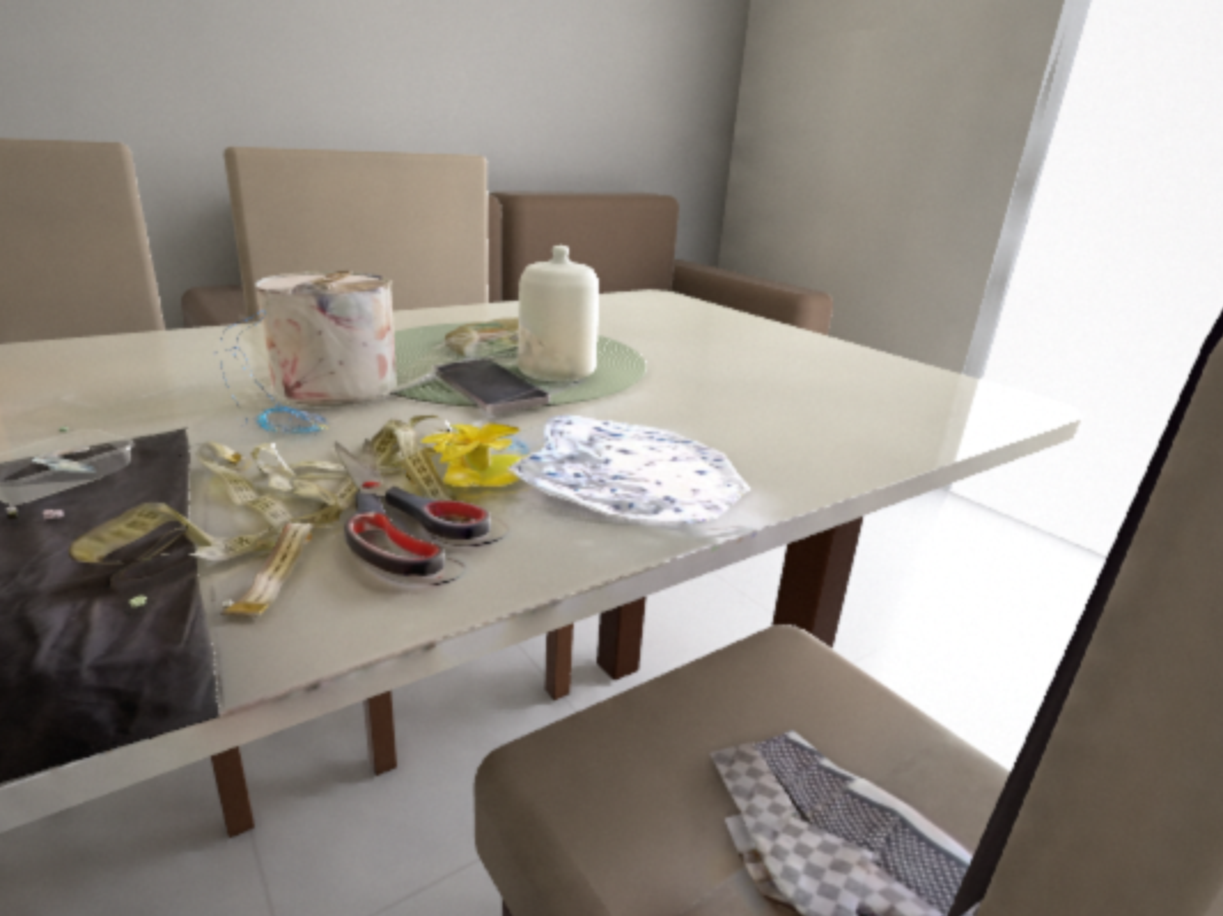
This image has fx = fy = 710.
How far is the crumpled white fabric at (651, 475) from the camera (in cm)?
58.1
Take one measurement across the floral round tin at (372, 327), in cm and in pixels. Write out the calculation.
Real size ~ 14.1 cm
Opposite edges: (372, 275), (372, 401)
Size in the image = 401 - 275 = 126 px
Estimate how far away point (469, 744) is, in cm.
133.3
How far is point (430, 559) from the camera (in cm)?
44.1
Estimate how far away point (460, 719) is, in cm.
139.0
